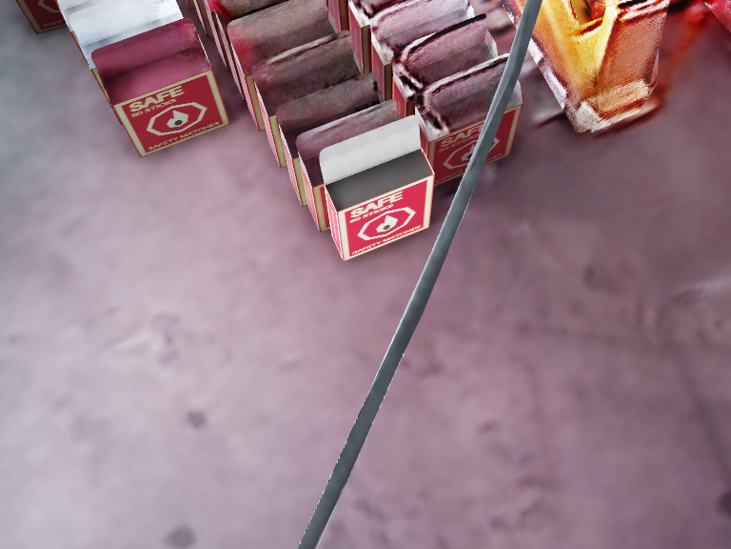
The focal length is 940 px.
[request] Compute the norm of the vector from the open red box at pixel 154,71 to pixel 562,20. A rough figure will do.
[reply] roughly 9 in
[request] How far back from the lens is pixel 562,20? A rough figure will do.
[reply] roughly 22 in
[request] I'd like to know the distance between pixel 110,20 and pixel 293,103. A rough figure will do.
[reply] roughly 5 in
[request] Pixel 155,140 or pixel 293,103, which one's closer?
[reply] pixel 293,103
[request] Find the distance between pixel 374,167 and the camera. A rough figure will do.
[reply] roughly 20 in
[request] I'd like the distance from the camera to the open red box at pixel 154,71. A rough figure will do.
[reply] roughly 22 in
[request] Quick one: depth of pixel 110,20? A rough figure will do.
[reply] roughly 22 in
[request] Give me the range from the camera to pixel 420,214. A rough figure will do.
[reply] roughly 22 in
